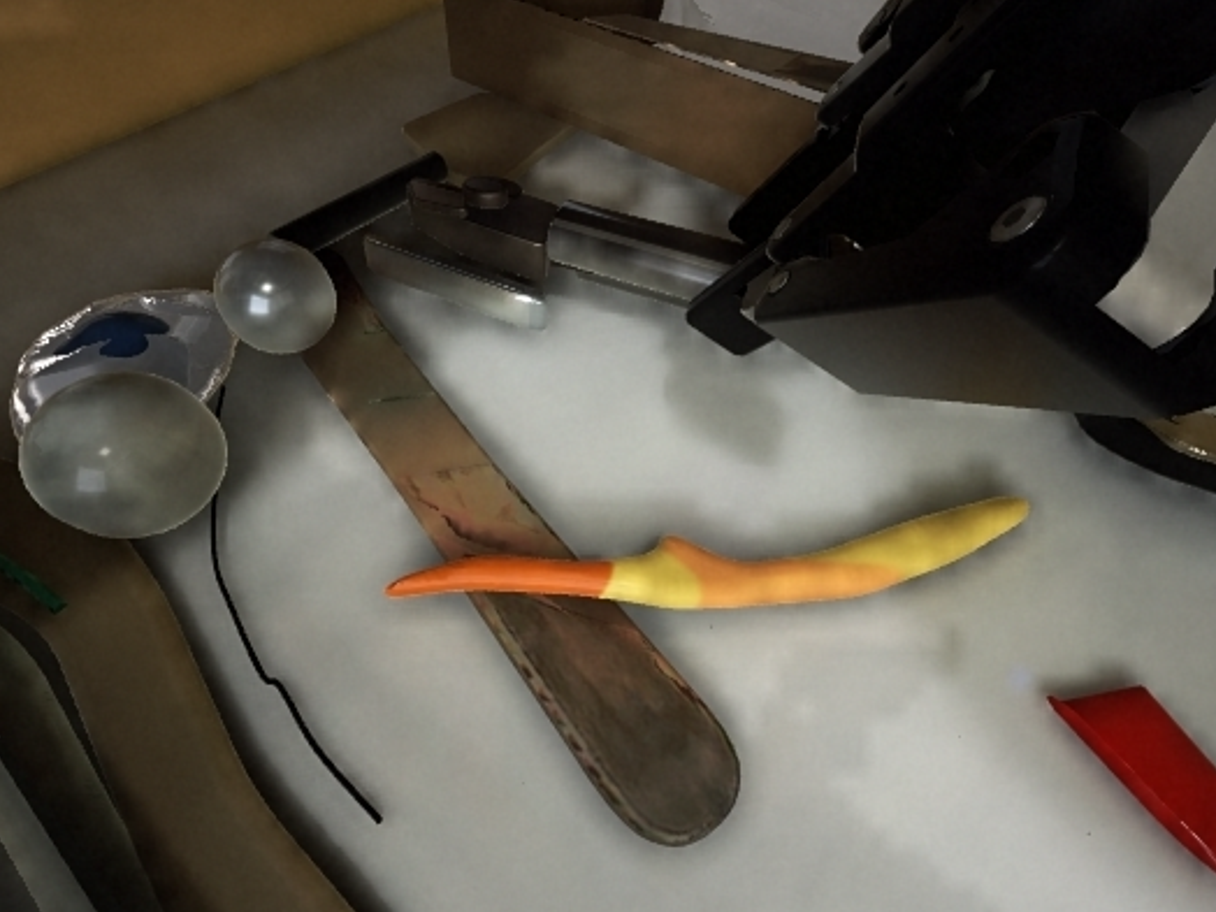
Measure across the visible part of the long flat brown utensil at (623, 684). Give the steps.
Physical span ~ 2.9 cm
Endpoints: (559, 733), (663, 655)
Span in pixels = sqrt((663 - 559)**2 + (733 - 655)**2) = 130 px
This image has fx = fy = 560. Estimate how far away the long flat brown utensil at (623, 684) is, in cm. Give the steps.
Depth = focal length * physical span / span in pixels = 560 * 2.9 / 130 = 12.5 cm
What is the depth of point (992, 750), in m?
0.122
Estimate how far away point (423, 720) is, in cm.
12.9
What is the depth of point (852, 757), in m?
0.122
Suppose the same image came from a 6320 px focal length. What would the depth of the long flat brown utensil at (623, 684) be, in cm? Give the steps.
Depth = focal length * physical span / span in pixels = 6320 * 2.9 / 130 = 141.0 cm
